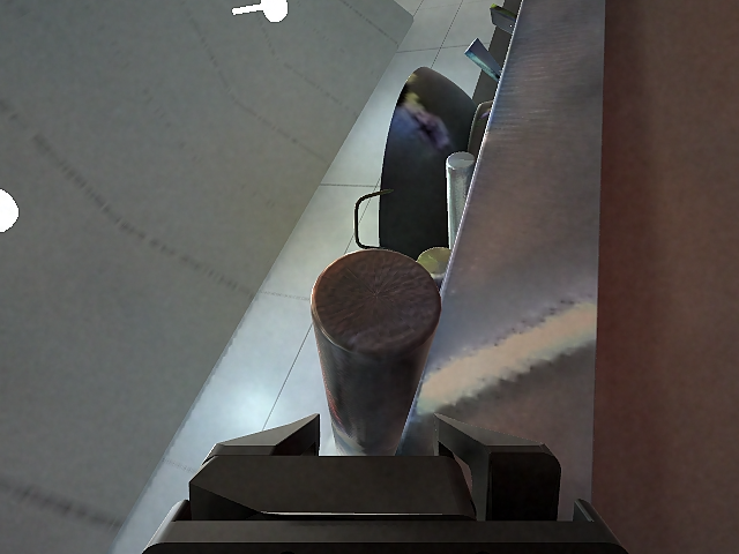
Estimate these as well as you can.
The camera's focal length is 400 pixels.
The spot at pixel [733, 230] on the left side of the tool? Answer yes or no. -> No.
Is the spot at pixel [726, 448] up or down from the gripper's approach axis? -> Down.
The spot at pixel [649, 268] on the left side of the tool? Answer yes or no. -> No.
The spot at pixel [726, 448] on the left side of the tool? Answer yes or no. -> No.
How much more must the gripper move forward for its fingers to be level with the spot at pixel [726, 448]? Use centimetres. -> ~4.4 cm.
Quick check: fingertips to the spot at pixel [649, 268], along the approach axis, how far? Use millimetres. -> ~141 mm.
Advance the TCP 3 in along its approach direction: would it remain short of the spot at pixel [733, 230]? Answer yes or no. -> Yes.
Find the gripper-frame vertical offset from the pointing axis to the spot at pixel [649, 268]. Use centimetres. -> 5.5 cm up.
